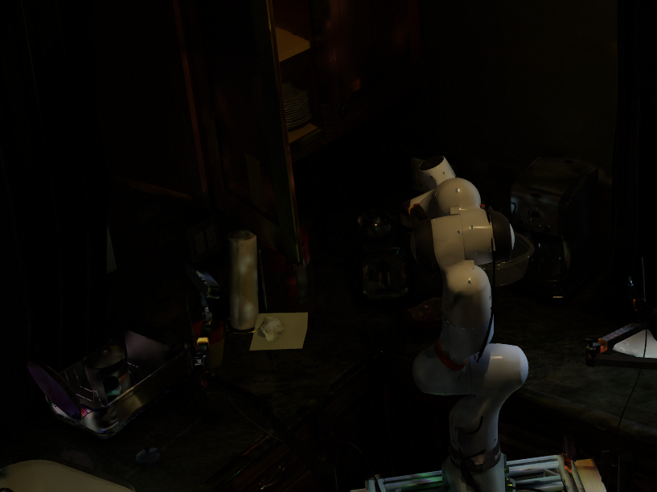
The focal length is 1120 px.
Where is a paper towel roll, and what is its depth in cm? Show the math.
Location: (244, 252)
Opposite edges: (241, 229), (245, 329)
Size in the image = sqrt((245 - 241)^2 + (329 - 229)^2) = 100 px
True size ≈ 29.2 cm
Depth = focal length * true size / size in the image = 1120 * 29.2 / 100 = 327.0 cm
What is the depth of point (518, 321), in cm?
316.6
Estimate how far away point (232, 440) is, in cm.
275.8
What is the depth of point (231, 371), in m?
3.04
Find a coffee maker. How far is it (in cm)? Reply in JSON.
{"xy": [544, 186], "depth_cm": 314.5}
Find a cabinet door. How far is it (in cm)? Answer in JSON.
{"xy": [231, 132], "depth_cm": 259.5}
